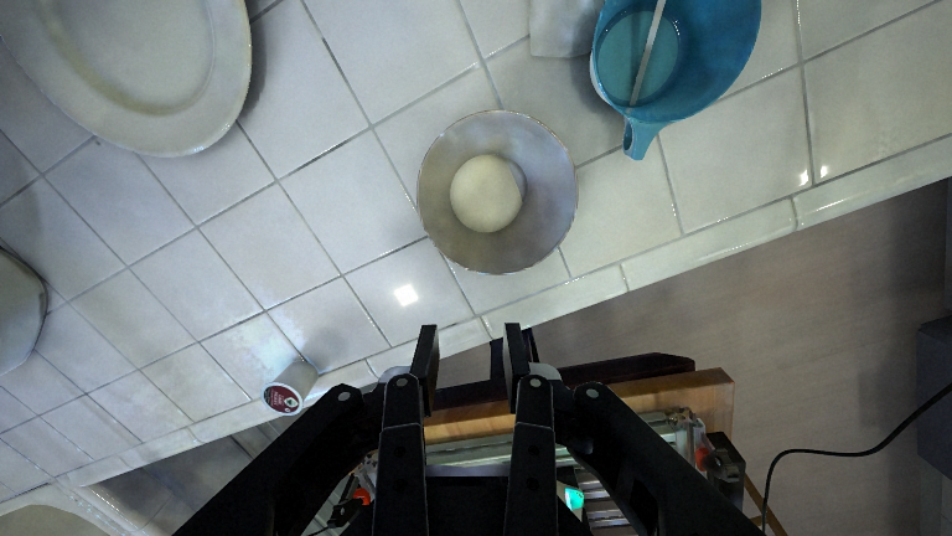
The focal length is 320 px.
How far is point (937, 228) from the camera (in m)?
1.169
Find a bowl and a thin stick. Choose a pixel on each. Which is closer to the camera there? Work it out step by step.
Bowl: at (513, 247), depth ~ 29.0 cm
Thin stick: at (658, 9), depth ~ 20.6 cm
Comparison: 20.6 < 29.0
Answer: thin stick
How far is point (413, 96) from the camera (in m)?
0.278
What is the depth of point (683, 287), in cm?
132.2
